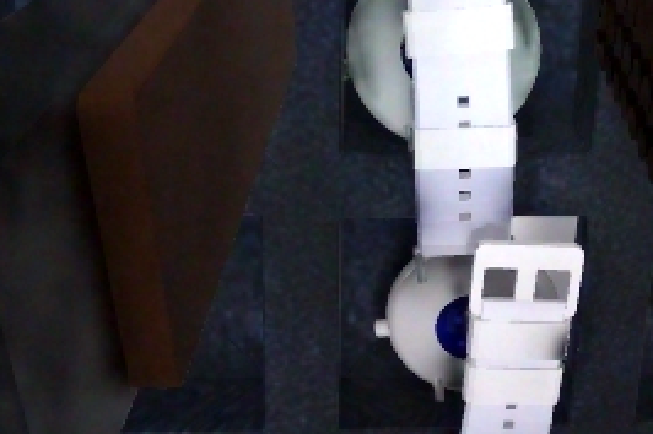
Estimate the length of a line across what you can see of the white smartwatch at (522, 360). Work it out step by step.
True size ≈ 2.3 cm
Edges: (466, 355), (562, 365)
Size in pixels = √((562 - 466)² + (365 - 355)²) = 97 px
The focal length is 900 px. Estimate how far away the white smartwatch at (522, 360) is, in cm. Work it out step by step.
Depth = focal length × true size / size in pixels = 900 × 2.3 / 97 = 21.3 cm
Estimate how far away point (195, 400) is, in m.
0.23
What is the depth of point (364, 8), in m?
0.20
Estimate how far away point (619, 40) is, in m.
0.09
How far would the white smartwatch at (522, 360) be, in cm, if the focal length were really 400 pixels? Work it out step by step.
Depth = focal length × true size / size in pixels = 400 × 2.3 / 97 = 9.5 cm
